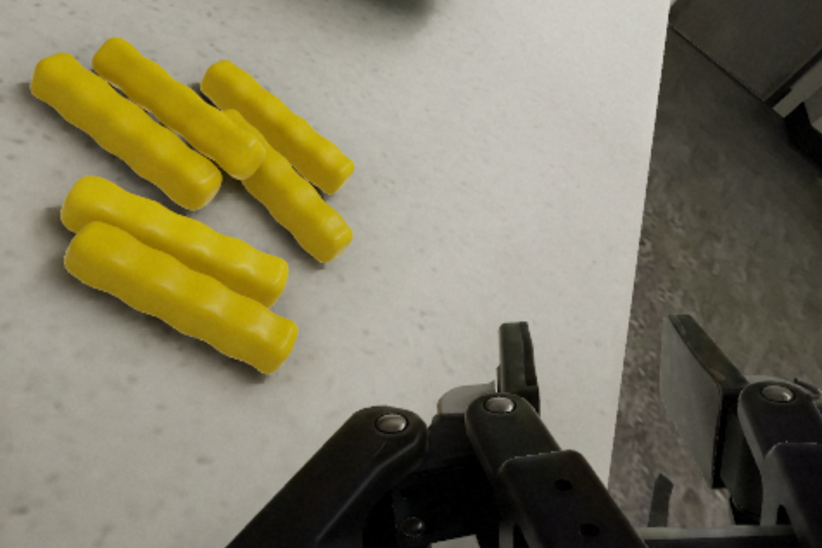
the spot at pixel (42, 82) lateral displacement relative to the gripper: 134 mm left
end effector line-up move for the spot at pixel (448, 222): 32 mm left / 8 mm up
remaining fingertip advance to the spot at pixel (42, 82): 28 mm
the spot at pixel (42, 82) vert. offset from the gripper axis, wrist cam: 60 mm up
